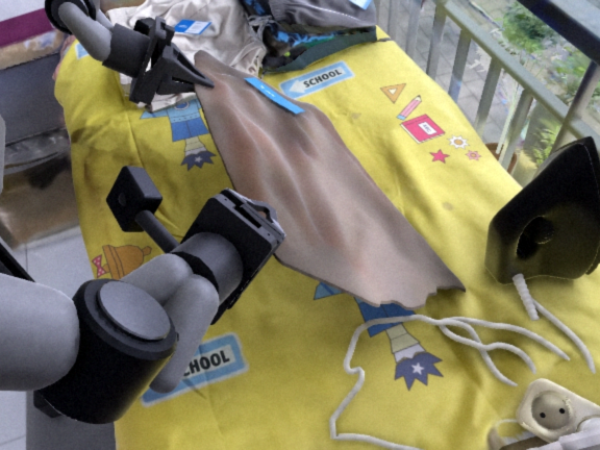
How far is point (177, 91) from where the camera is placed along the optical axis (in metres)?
0.667

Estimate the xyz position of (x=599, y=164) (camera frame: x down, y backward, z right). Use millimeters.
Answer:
(-60, -522, 293)

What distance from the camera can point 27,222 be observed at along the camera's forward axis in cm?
158.2

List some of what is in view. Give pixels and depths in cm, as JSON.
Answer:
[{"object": "brown garment", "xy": [352, 229], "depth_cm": 62.1}, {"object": "white cord", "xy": [347, 436], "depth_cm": 53.4}, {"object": "black electric iron", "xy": [553, 227], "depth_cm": 57.9}]

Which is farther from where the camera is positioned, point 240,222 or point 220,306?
point 220,306

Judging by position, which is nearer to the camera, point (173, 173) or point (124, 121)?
point (173, 173)

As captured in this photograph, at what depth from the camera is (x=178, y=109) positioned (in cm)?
91.8

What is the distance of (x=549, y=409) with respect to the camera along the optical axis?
0.543 meters

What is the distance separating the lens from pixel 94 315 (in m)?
0.254

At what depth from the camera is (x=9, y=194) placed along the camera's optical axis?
4.851ft

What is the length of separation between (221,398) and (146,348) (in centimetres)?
35.0

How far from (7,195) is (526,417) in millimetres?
1492

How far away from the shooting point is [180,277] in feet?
1.172

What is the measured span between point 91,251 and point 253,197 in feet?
1.085

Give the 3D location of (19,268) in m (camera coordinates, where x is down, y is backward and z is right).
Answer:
(0.078, -0.878, -0.506)

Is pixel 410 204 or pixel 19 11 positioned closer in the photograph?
pixel 410 204

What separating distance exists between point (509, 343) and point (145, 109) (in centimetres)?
70.1

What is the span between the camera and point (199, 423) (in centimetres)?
56.7
